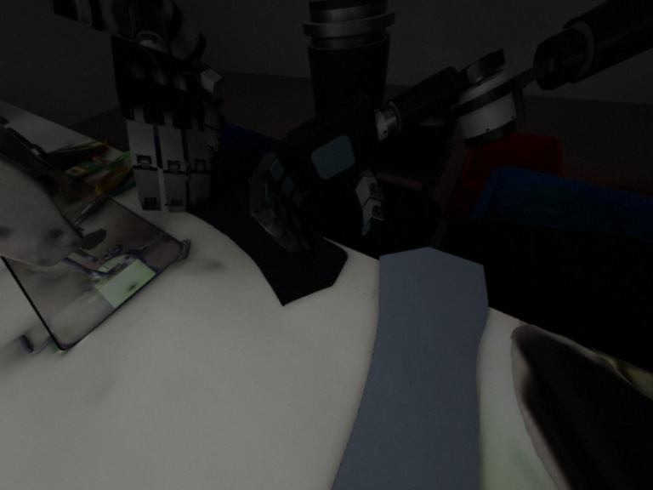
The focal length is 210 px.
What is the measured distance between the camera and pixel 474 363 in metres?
0.203

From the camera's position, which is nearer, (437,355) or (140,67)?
(437,355)

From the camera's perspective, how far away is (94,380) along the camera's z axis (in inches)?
9.22

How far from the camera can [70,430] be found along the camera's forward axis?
20.9 centimetres

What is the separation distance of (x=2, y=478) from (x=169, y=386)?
14.6 cm

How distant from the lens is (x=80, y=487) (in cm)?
18.3

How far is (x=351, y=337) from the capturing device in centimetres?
23.7

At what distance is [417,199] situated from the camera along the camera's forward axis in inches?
34.63

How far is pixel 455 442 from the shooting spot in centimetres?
17.2

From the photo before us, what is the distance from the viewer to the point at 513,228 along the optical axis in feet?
1.411

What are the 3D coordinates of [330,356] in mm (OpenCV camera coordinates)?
(4, 121, 227)

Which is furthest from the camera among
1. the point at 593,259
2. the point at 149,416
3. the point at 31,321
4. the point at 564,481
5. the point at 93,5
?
the point at 93,5

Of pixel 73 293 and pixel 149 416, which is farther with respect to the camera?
pixel 73 293

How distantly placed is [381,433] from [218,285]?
0.827 ft

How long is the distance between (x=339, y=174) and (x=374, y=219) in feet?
0.313

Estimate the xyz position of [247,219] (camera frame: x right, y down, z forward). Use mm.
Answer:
(-139, -45, 367)

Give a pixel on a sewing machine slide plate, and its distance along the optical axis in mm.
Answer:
[113, 288], 307 mm

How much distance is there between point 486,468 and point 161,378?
31.6cm

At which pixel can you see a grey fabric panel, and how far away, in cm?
(416, 451), 17.1 cm
